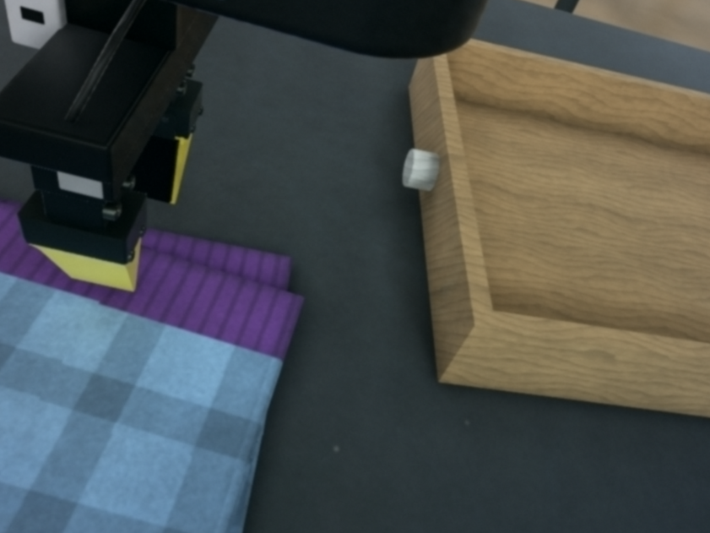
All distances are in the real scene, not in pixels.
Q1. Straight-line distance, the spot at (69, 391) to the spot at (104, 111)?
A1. 111 mm

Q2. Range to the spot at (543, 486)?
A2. 226 mm

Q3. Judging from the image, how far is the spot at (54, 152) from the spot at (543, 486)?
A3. 194 mm

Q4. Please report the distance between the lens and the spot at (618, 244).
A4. 322 mm

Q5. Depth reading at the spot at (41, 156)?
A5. 120 mm

